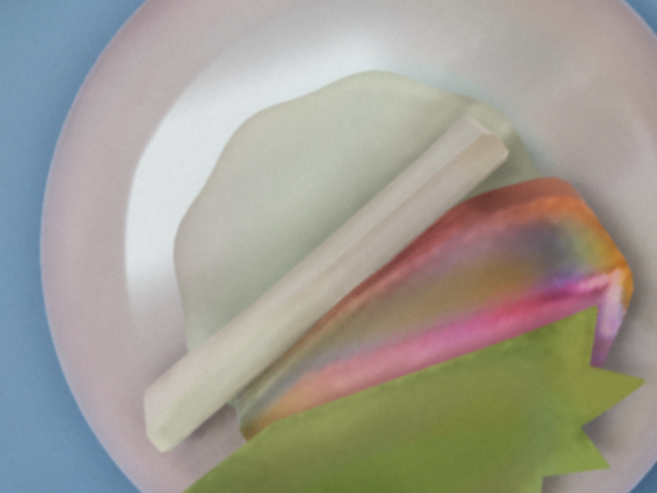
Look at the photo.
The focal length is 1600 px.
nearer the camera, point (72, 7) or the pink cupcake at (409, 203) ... The pink cupcake at (409, 203)
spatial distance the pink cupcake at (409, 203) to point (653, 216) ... 2.5 cm
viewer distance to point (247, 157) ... 14.6 cm
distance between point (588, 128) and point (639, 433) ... 2.9 cm
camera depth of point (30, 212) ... 18.7 cm
